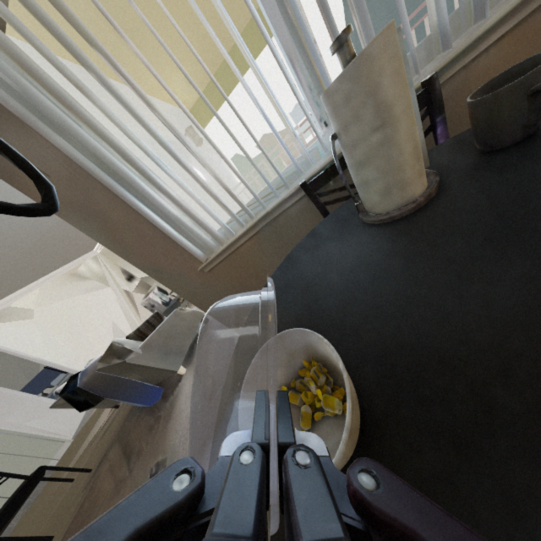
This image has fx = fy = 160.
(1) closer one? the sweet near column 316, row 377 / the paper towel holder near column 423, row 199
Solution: the sweet
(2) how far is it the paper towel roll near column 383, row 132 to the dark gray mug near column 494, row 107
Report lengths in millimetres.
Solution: around 195 mm
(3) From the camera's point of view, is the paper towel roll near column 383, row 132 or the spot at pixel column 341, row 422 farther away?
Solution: the paper towel roll near column 383, row 132
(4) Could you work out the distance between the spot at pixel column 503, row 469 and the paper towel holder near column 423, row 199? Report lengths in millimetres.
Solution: around 401 mm
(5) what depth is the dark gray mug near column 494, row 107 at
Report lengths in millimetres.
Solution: around 289 mm
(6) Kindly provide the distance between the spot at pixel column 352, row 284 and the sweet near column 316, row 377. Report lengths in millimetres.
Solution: around 195 mm
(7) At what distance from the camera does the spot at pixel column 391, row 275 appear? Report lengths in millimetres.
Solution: around 296 mm
